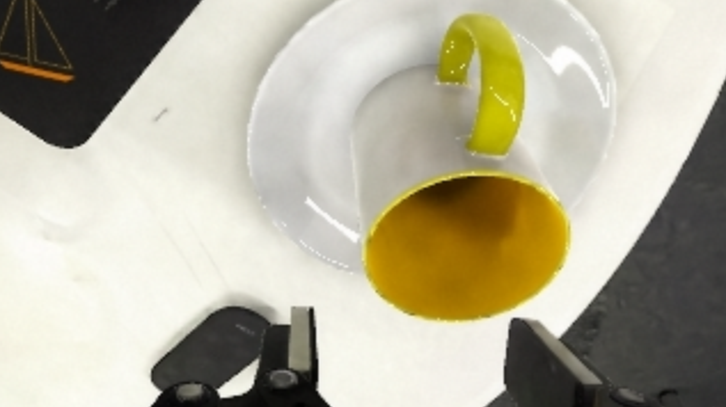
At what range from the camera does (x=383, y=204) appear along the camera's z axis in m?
0.213

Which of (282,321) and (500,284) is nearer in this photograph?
(500,284)

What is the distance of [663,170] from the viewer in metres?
0.338

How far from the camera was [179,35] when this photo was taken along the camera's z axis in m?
0.262

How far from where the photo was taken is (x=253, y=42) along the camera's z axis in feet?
0.878

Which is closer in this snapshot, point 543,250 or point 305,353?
point 305,353

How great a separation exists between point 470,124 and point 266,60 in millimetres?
111

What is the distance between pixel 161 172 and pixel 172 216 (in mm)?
33

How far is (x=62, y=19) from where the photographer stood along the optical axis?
0.249m

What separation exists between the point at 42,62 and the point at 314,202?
0.167 metres

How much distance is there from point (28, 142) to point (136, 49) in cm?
9.4

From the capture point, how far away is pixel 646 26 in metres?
0.282

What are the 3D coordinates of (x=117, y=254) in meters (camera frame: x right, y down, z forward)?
(-0.165, 0.035, 0.349)

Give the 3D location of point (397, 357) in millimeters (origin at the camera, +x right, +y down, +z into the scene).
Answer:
(23, 117, 431)

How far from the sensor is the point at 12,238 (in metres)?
0.334

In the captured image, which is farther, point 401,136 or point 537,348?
point 401,136

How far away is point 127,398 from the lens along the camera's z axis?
44.7 centimetres

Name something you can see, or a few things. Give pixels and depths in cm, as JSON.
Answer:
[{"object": "white mug", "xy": [456, 184], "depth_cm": 31.5}]
